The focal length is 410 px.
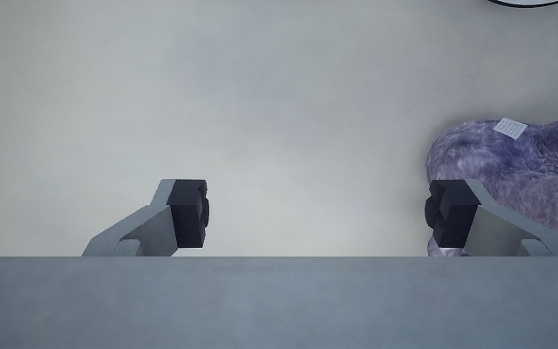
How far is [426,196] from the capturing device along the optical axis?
0.496 m

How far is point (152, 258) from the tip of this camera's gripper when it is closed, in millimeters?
68

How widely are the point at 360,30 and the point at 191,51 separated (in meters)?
0.164

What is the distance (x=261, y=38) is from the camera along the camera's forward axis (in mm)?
389

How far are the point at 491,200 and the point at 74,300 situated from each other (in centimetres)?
11.7

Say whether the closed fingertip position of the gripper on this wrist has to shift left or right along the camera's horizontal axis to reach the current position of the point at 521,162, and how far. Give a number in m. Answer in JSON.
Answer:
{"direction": "right", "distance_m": 0.195}

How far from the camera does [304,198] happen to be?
50.2 centimetres

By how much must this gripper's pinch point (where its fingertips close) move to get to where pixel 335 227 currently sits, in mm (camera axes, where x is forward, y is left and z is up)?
(385, -60, -62)

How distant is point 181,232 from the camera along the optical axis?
0.130 meters

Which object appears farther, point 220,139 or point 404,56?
point 220,139

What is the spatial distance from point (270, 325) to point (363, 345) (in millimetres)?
17

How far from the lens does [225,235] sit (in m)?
0.542

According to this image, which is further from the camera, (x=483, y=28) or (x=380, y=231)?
(x=380, y=231)

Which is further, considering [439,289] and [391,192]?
[391,192]

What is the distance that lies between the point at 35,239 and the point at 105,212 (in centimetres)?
12.2

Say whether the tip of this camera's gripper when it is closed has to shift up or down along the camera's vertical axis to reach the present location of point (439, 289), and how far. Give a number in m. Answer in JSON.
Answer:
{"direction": "down", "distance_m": 0.017}

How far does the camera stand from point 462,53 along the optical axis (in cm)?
39.3

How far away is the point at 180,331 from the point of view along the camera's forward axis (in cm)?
7.5

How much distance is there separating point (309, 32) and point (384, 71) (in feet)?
0.281

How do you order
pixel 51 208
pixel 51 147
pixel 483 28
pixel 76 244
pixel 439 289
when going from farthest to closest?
pixel 76 244
pixel 51 208
pixel 51 147
pixel 483 28
pixel 439 289

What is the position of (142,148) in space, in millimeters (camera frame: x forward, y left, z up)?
(465, 157, 30)

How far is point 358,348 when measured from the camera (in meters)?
0.073

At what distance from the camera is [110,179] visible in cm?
49.2

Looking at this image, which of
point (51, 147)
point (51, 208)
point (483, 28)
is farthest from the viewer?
point (51, 208)

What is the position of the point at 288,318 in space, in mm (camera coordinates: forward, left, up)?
(78, -2, -28)

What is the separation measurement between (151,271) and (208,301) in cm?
1.6

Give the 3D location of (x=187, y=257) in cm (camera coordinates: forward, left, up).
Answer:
(9.3, 2.1, -1.9)
